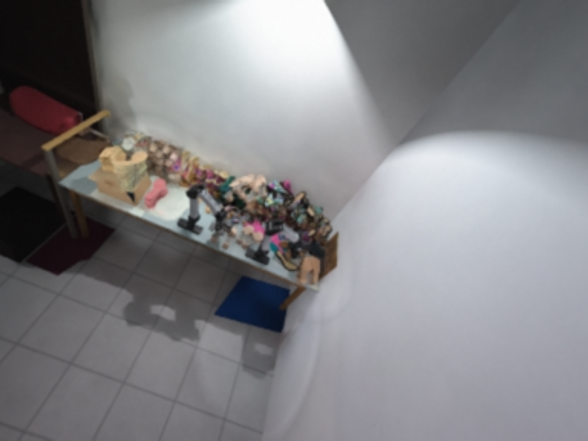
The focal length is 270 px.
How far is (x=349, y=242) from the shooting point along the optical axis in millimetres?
2025

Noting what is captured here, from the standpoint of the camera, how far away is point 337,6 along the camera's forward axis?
1477 millimetres

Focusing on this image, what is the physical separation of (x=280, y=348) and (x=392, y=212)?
5.251ft

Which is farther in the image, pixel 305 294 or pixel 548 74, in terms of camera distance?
pixel 305 294

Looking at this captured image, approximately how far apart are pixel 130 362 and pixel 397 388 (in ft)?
6.224

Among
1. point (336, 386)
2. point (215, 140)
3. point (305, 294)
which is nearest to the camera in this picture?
point (336, 386)

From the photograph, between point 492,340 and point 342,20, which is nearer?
point 492,340

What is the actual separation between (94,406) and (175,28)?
101.94 inches

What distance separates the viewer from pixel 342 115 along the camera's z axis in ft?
6.150

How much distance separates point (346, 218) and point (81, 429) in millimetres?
2387

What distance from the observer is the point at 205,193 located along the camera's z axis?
5.571 ft

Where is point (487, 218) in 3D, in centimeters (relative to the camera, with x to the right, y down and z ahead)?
(67.9, -0.9, 106.2)

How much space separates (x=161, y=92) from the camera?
75.18 inches

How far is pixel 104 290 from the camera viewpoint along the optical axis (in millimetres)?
2113

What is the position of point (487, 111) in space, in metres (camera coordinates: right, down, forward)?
(0.829, -0.481, 1.297)

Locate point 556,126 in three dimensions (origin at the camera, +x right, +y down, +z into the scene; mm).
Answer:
(824, -302, 979)

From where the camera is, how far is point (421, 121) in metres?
1.793

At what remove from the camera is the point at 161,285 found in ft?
7.723

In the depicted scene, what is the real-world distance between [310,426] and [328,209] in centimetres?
158.7

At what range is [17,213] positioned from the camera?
84.37 inches

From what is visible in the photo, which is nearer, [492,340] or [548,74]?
[492,340]

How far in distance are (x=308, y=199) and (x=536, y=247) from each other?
167.8 centimetres

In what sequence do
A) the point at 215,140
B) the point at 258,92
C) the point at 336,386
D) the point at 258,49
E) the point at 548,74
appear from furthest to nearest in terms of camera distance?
the point at 215,140 → the point at 258,92 → the point at 258,49 → the point at 336,386 → the point at 548,74
